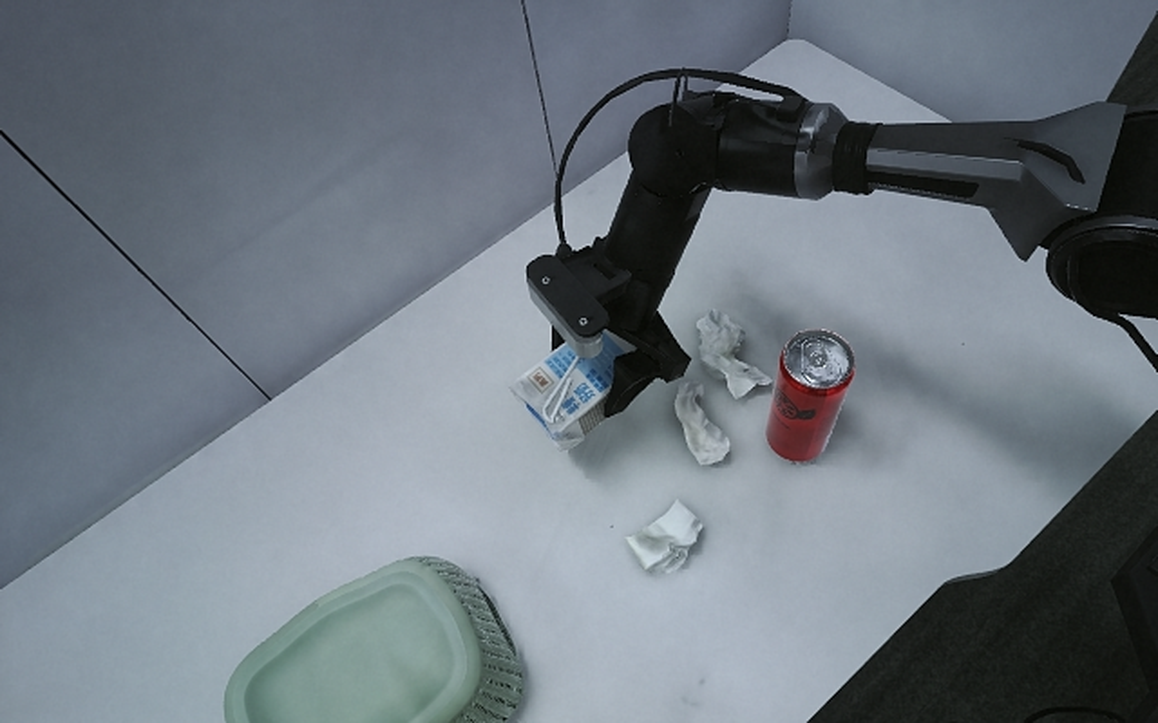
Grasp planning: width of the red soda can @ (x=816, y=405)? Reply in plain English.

Close to 5.4 cm.

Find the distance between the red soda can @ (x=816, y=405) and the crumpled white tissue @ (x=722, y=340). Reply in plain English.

Straight line: 16.4 cm.

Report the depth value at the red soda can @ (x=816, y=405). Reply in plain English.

That's 58.4 cm.

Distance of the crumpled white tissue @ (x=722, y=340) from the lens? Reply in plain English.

The depth is 73.2 cm.

